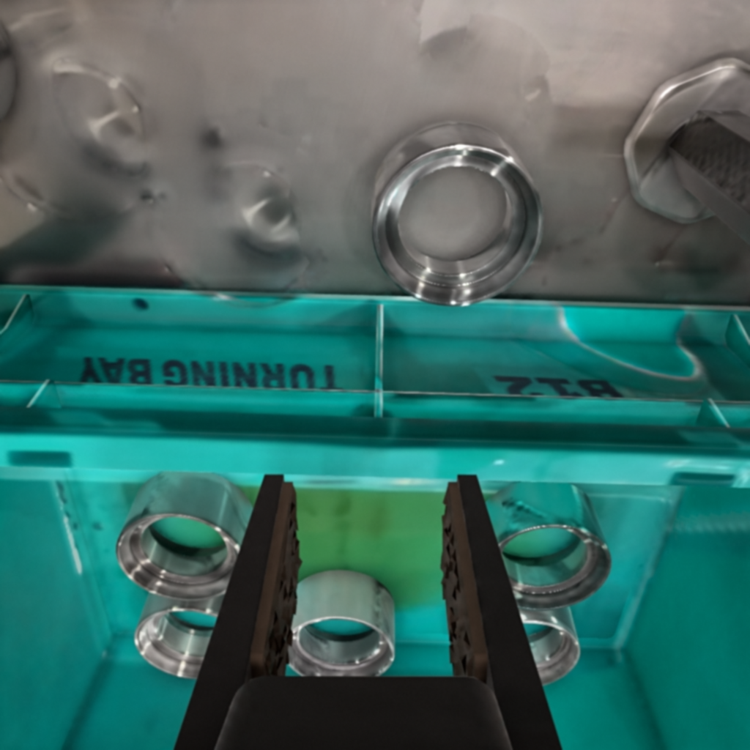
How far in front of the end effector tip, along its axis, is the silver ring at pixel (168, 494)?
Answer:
0.199 metres
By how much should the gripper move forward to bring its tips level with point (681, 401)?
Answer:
0.112 metres
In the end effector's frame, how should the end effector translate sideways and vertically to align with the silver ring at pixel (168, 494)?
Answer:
0.116 metres to the left, 0.148 metres down
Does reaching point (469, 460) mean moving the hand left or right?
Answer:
right
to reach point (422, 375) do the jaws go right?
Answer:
yes
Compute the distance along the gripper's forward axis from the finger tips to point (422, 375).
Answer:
0.152 metres
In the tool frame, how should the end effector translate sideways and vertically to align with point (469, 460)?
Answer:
0.034 metres to the right, 0.041 metres down
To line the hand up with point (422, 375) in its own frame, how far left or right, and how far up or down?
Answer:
0.022 metres to the right, 0.045 metres down
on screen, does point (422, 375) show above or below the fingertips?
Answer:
above
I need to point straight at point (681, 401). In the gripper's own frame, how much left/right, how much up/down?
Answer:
0.118 metres to the right, 0.035 metres down
